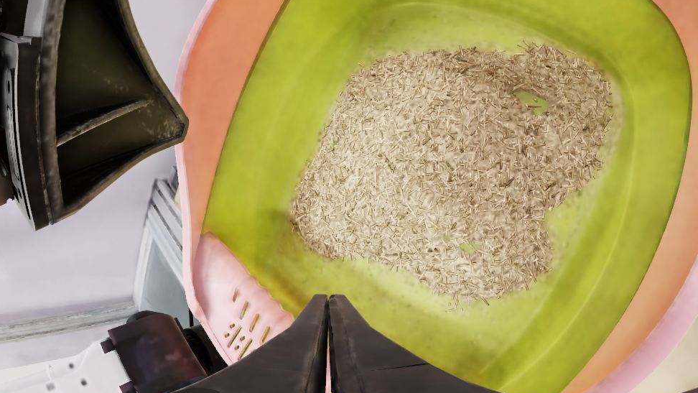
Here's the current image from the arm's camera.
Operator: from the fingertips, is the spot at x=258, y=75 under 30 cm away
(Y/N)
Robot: Y.
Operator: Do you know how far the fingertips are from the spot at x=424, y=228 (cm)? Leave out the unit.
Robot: 13.2
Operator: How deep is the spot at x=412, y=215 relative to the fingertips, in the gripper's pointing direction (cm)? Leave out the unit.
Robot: 10.7
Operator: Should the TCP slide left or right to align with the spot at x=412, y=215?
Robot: right
